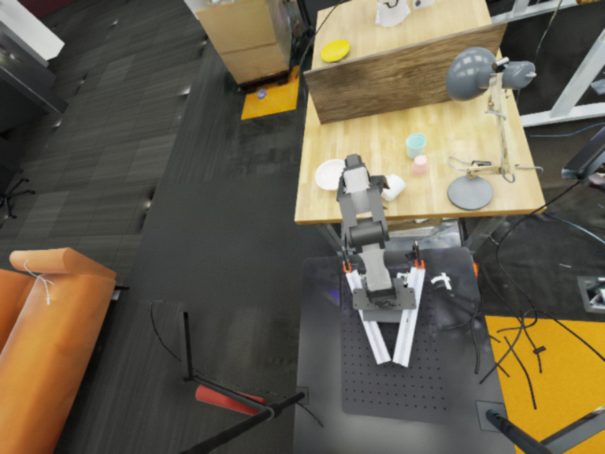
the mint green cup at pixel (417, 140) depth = 42.5 in
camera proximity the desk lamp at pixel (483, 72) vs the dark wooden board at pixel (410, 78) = the desk lamp
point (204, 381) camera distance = 28.8 in
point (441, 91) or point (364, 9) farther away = point (364, 9)
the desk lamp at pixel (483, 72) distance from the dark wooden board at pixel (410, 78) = 18.3 in
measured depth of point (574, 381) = 47.4 in
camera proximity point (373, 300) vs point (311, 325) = point (373, 300)
